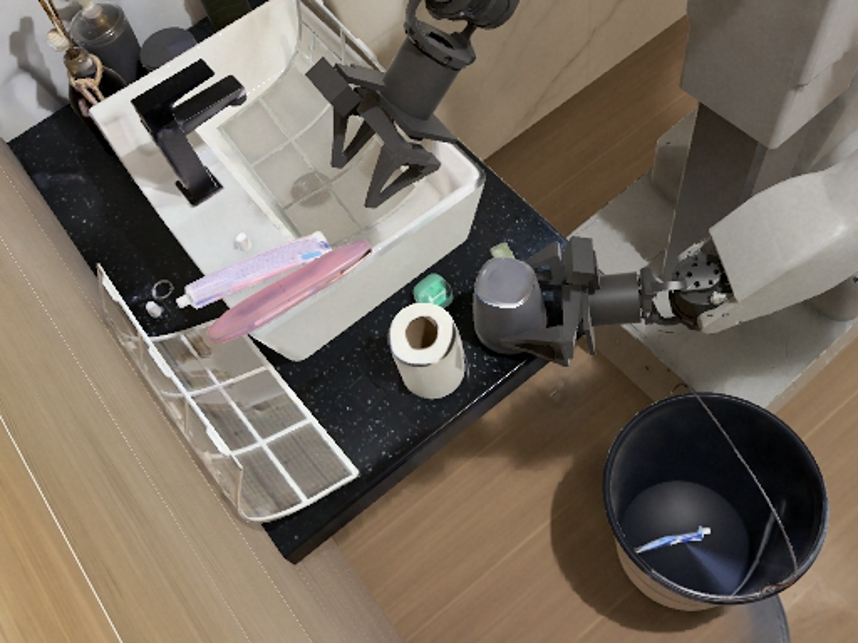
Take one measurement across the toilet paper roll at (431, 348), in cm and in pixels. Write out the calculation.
Physical span ≈ 7.4 cm
Edge pixels: (397, 363), (460, 336)
Span in pixels = √((460 − 397)² + (363 − 336)²) = 69 px
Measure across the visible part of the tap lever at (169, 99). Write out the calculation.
Physical span ≈ 8.9 cm
Edge pixels: (139, 118), (214, 73)
Span in pixels = √((214 − 139)² + (118 − 73)²) = 87 px
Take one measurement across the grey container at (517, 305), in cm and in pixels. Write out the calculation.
Physical span ≈ 8.1 cm
Edge pixels: (474, 305), (544, 305)
Span in pixels = 544 − 474 = 70 px
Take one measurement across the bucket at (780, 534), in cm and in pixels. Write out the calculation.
Physical span ≈ 33.9 cm
Edge pixels: (610, 525), (817, 462)
Span in pixels = √((817 − 610)² + (525 − 462)²) = 216 px
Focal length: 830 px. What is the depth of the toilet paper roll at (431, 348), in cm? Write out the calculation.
Distance from the camera = focal length × physical span / span in pixels = 830 × 7.4 / 69 = 89.0 cm
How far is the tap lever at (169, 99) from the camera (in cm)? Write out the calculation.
Distance from the camera = focal length × physical span / span in pixels = 830 × 8.9 / 87 = 84.9 cm
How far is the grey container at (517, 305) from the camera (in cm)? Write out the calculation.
Distance from the camera = focal length × physical span / span in pixels = 830 × 8.1 / 70 = 96.0 cm
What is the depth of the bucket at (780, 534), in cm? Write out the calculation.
Distance from the camera = focal length × physical span / span in pixels = 830 × 33.9 / 216 = 130.3 cm
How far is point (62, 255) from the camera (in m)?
0.95
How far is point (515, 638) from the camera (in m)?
1.57
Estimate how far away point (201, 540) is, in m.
0.59
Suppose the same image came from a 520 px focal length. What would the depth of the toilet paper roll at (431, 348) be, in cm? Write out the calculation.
Distance from the camera = focal length × physical span / span in pixels = 520 × 7.4 / 69 = 55.8 cm
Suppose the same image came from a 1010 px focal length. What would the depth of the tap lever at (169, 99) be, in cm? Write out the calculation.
Distance from the camera = focal length × physical span / span in pixels = 1010 × 8.9 / 87 = 103.3 cm
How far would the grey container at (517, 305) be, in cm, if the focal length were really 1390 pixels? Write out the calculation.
Distance from the camera = focal length × physical span / span in pixels = 1390 × 8.1 / 70 = 160.8 cm
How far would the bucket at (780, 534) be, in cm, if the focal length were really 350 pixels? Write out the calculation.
Distance from the camera = focal length × physical span / span in pixels = 350 × 33.9 / 216 = 54.9 cm
